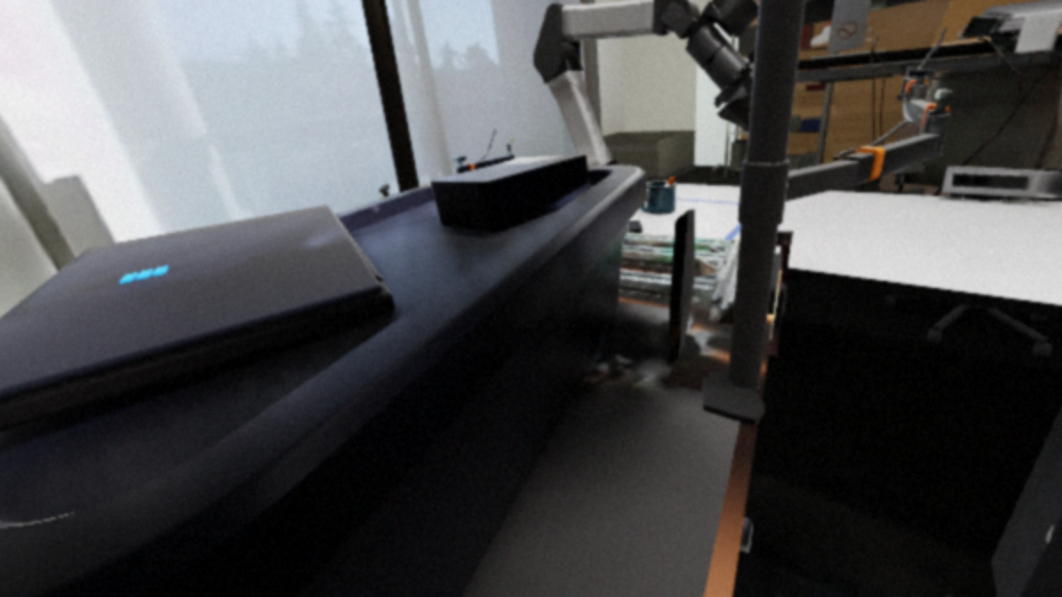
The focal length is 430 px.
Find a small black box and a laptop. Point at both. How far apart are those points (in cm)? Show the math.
Small black box: at (483, 200), depth ~ 43.6 cm
Laptop: at (122, 336), depth ~ 24.0 cm
Offset across the image ~ 19.4 cm
Depth offset = 43.6 - 24.0 = 19.6 cm
Straight-line distance = sqrt(offset across the image**2 + depth offset**2) = sqrt(19.4**2 + 19.6**2) = 27.6 cm
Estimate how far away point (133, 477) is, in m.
0.17
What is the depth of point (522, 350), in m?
0.32
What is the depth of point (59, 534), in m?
0.12
